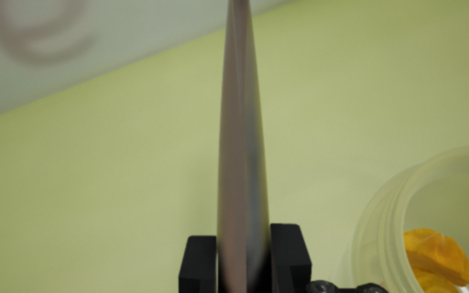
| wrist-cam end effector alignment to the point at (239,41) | Left by 0.001 m; up by 0.049 m |
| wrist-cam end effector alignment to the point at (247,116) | Right by 0.001 m; up by 0.032 m |
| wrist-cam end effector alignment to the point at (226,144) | Left by 0.004 m; up by 0.026 m |
